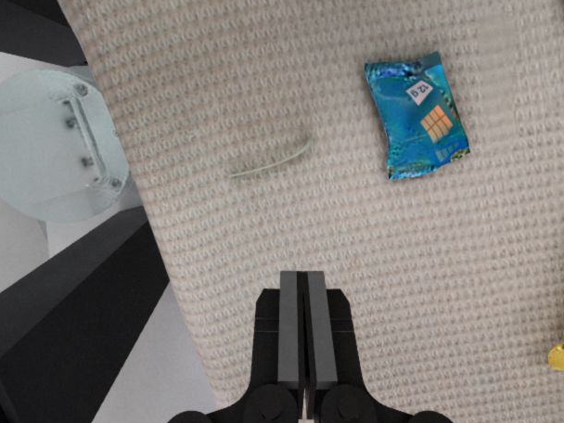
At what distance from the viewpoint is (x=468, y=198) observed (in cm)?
33.5

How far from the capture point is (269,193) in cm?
32.6

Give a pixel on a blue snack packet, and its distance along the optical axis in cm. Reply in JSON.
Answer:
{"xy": [427, 136], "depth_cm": 30.1}

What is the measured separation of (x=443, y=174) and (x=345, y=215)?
85 mm

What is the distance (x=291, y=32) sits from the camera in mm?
300

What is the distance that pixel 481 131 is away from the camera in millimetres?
323

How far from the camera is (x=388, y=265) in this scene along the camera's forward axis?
1.137 ft

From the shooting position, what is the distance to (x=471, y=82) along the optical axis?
1.028ft

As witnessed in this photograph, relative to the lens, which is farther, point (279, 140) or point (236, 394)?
point (236, 394)

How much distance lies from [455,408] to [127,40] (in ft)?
1.380

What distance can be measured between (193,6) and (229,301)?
0.752 ft

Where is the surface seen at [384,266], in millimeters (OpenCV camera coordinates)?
(87, 47, 347)

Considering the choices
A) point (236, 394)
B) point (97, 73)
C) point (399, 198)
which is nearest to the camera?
point (97, 73)

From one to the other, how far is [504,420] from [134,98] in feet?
1.426

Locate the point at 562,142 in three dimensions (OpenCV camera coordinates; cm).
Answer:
(22.4, -5.5, 32.8)

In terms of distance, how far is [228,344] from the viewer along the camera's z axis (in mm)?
356

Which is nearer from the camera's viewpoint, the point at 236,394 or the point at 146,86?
the point at 146,86

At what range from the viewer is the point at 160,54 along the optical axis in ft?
0.976
